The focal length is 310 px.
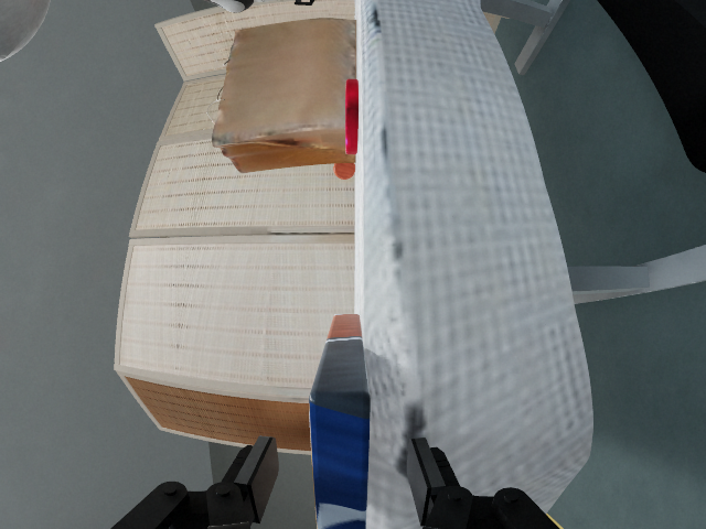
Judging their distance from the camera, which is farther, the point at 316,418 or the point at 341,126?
the point at 341,126

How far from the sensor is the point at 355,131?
0.306 m

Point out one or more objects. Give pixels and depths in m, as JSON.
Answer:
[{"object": "brown paper bag", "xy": [281, 105], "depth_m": 0.481}]

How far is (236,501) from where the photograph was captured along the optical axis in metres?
0.074

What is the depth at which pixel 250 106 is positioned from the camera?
484mm

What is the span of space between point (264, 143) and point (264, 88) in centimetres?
10.6

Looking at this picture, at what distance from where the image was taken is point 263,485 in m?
0.096

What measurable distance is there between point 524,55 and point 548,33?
6.83 inches

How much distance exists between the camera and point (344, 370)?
0.125 m

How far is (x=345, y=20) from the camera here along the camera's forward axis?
494mm

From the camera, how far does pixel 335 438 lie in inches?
3.95

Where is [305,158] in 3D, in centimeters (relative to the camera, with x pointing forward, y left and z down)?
(59.5, 9.7, -21.4)

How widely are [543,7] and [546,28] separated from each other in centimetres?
8.4

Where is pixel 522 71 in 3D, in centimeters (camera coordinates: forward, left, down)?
(98.3, -70.7, -80.8)

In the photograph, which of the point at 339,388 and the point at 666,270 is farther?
the point at 666,270

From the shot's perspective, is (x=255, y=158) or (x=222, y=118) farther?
(x=255, y=158)

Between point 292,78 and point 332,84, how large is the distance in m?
0.075

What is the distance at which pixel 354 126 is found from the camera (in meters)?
0.302
